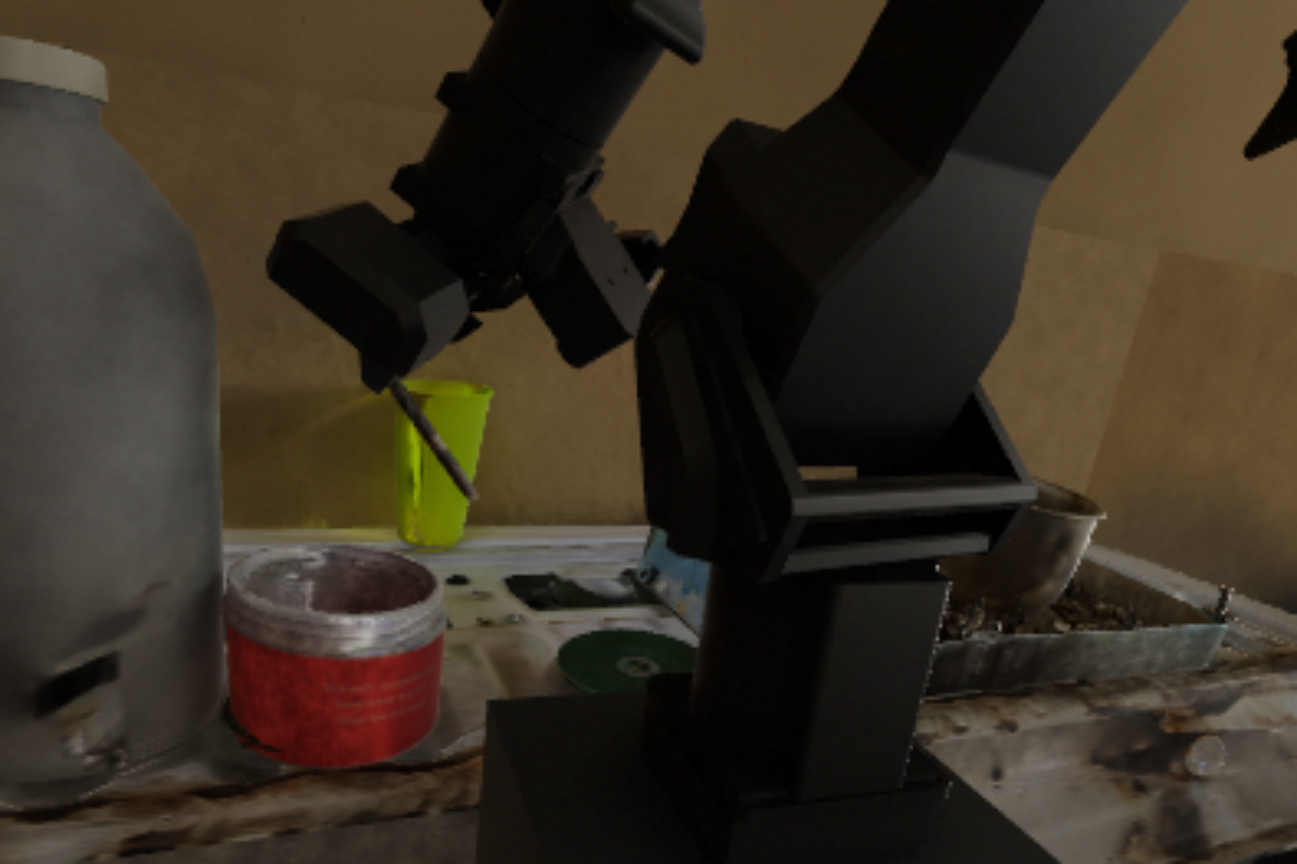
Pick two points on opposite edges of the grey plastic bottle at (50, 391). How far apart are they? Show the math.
Physical span ≈ 27.4 cm
Opposite edges: (6, 82), (104, 771)
Span in pixels = √((104 - 6)² + (771 - 82)²) = 696 px
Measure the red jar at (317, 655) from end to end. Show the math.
Physical span ≈ 9.7 cm
Opposite edges: (227, 655), (443, 655)
Span in pixels = 443 - 227 = 216 px
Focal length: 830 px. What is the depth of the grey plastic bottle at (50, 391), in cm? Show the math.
Distance from the camera = focal length × physical span / span in pixels = 830 × 27.4 / 696 = 32.7 cm
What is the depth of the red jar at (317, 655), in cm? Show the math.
Distance from the camera = focal length × physical span / span in pixels = 830 × 9.7 / 216 = 37.3 cm
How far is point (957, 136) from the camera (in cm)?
15.9
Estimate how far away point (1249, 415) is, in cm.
114.9
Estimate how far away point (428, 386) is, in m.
0.699
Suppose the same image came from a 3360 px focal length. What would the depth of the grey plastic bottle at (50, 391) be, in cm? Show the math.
Distance from the camera = focal length × physical span / span in pixels = 3360 × 27.4 / 696 = 132.3 cm
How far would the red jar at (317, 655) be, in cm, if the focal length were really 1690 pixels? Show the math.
Distance from the camera = focal length × physical span / span in pixels = 1690 × 9.7 / 216 = 75.9 cm
